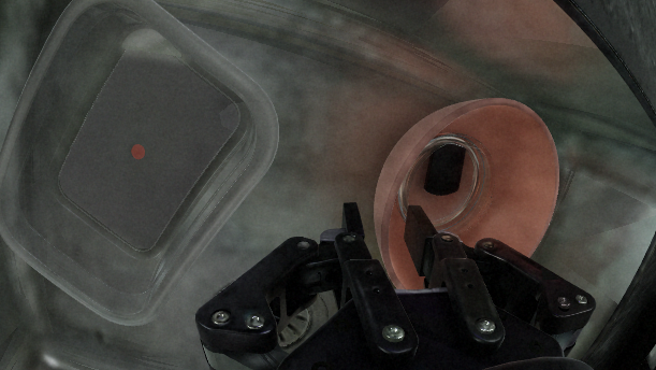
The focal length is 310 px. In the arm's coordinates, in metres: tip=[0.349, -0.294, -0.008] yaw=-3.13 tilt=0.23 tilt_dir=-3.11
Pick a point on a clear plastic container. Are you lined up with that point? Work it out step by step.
Clear plastic container: at (95, 180)
Where the gripper would land: (345, 179)
Offset right in the image: about -0.189 m
Offset up in the image: about 0.009 m
Image right, in the arm's axes = (cos(yaw), sin(yaw)) = (cos(-3.13), sin(-3.13)) = (-1.000, -0.012)
Image up, in the arm's axes = (-sin(yaw), cos(yaw)) = (0.012, -1.000)
Move = offset right * image right + offset up * image up = -0.189 * (-1.000, -0.012) + 0.009 * (0.012, -1.000) = (0.189, -0.007) m
Target = tip + move = (0.349, -0.294) + (0.189, -0.007) = (0.538, -0.301) m
Length of the move = sqrt(0.189^2 + (-0.007)^2) = 0.189 m
Lined up (within 0.02 m)? 0.189 >= 0.02, so no
